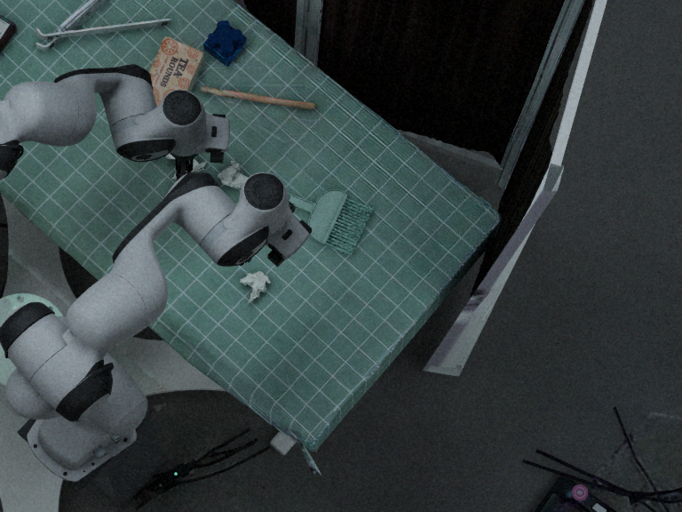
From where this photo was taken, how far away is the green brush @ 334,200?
4.56 m

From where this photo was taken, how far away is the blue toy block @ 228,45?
4.58 m

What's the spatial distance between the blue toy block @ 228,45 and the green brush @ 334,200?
0.38 m

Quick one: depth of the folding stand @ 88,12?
4.61 m

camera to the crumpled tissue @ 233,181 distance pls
4.54 m

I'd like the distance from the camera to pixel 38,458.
4.39 m

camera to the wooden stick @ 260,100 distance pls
4.60 m

